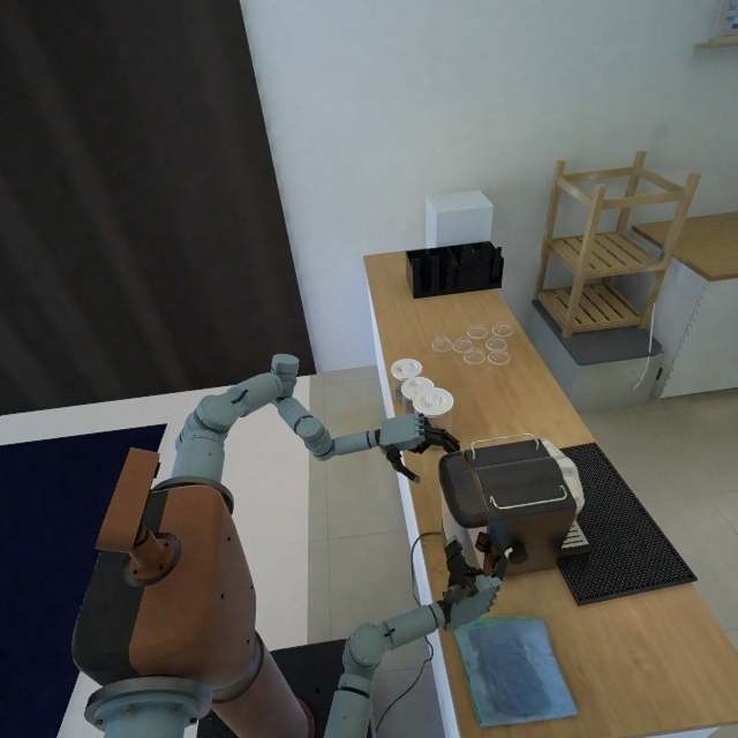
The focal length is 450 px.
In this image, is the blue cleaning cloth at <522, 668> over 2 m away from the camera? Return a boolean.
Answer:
false
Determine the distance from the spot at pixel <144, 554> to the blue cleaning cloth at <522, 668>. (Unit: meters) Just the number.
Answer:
0.80
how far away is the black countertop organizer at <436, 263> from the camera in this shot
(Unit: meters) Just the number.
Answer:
2.10
